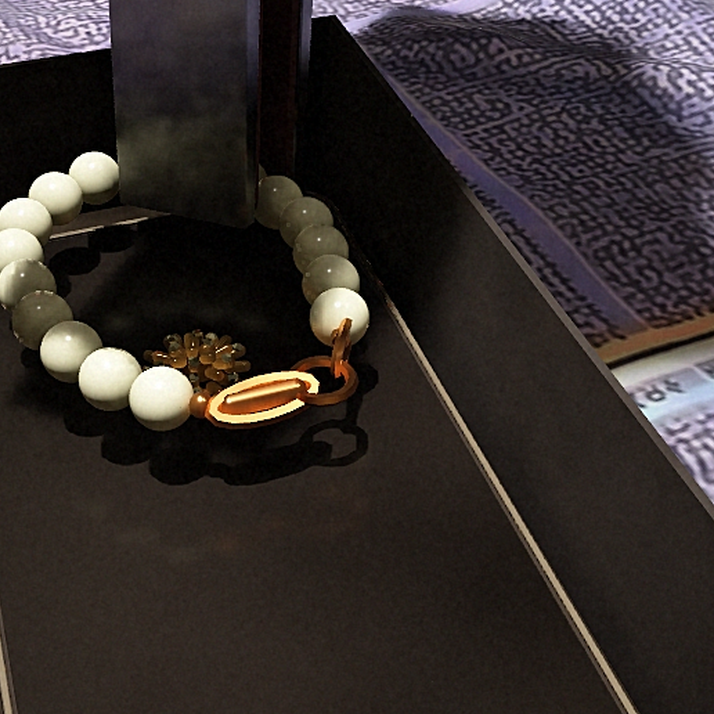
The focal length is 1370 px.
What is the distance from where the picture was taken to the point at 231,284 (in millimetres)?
248

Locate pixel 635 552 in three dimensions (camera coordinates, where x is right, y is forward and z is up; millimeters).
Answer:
(37, 181, -26)

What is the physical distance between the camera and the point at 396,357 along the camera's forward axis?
0.230 m

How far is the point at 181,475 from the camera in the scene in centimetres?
20.9

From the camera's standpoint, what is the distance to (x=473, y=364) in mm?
226

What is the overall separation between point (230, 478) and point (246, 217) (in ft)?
0.167

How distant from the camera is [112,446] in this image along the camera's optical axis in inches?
8.44

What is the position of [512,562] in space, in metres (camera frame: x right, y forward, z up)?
(0.022, 0.193, -0.029)

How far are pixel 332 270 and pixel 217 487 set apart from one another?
0.133 feet

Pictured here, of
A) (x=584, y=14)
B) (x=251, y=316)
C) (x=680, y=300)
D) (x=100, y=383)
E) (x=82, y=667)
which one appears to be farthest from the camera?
(x=584, y=14)

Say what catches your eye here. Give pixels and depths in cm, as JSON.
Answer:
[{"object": "beaded bracelet", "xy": [281, 401], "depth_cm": 20.1}]

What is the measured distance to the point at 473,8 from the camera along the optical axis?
365 mm

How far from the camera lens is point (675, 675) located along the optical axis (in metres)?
0.174

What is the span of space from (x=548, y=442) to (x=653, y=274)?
83mm

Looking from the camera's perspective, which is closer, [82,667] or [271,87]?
[82,667]

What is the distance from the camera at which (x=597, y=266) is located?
27.4 centimetres

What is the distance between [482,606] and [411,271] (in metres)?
0.080

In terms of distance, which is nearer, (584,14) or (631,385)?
(631,385)
